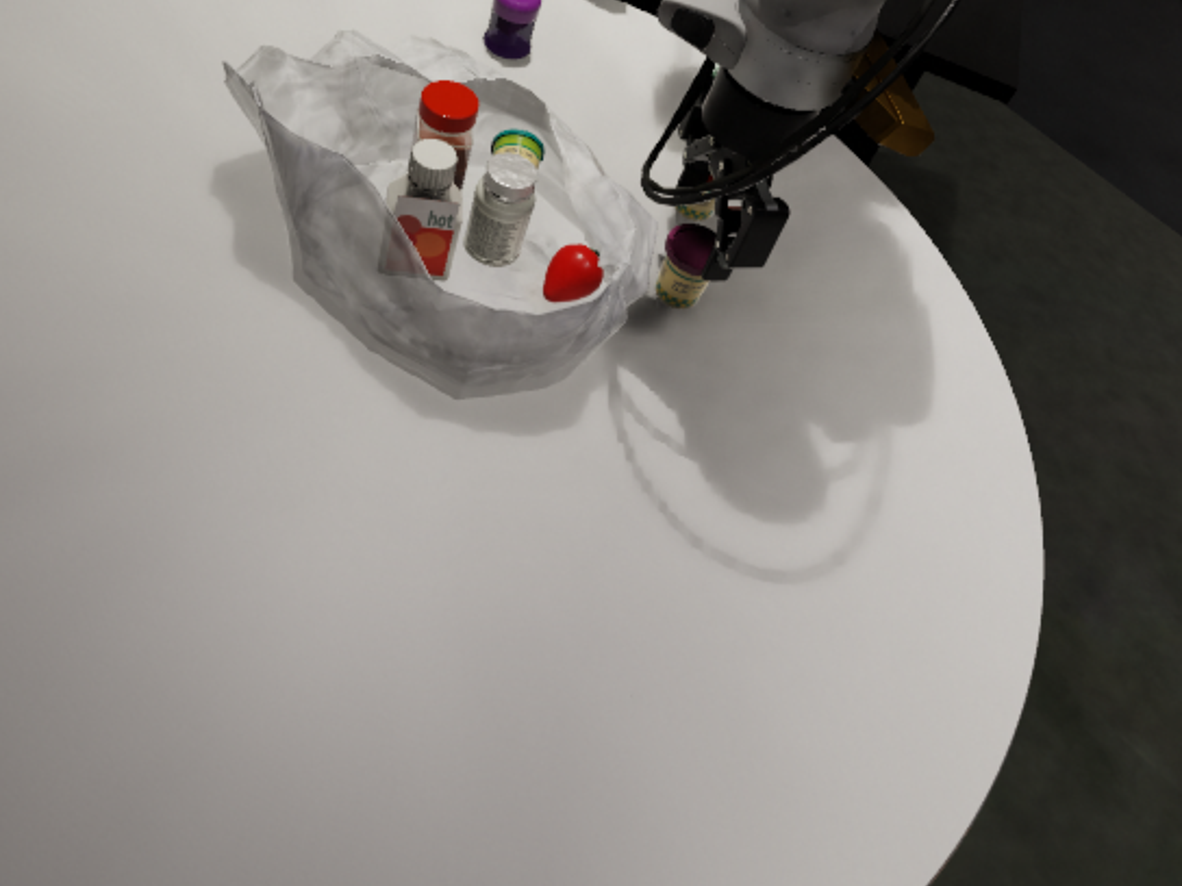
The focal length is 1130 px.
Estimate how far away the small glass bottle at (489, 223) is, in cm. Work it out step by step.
Physical size ≈ 4.4 cm
Edges: (469, 217), (525, 234)
Size in the image = √((525 - 469)² + (234 - 217)²) = 59 px
Depth = focal length · physical size / size in the image = 1130 · 4.4 / 59 = 84.3 cm
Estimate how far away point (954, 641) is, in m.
0.785
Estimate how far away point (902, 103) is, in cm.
75.7
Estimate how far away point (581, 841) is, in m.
0.639
